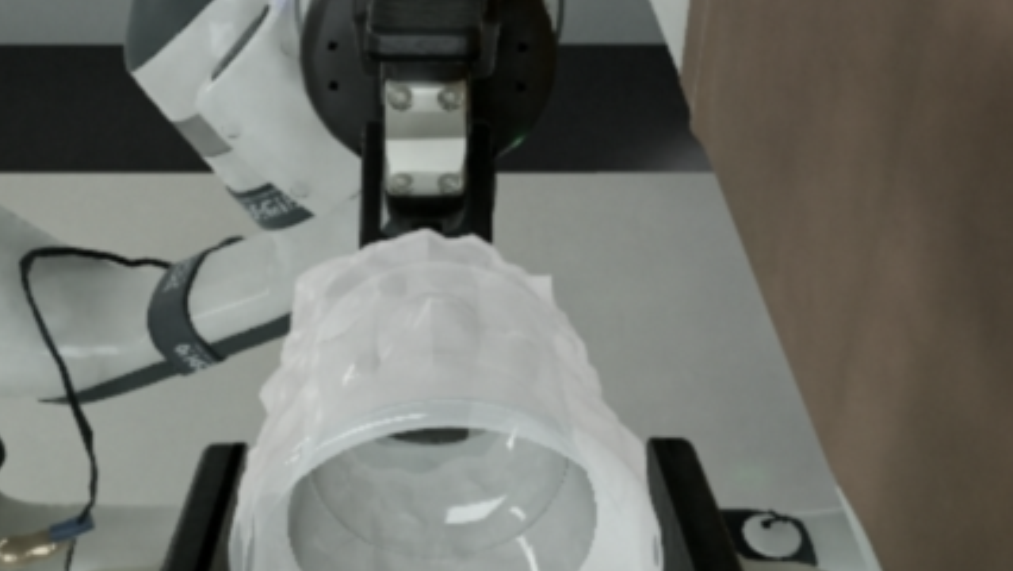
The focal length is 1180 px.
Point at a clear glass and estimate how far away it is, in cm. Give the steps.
Position in the image: (424, 472)
Opposite edges: (252, 447), (658, 523)
Size in the image = √((658 - 252)² + (523 - 447)²) = 413 px
Real size ≈ 5.5 cm
Depth = focal length × real size / size in the image = 1180 × 5.5 / 413 = 15.7 cm
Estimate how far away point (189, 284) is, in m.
0.55
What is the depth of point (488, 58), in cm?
29.8
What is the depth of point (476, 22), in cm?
22.2
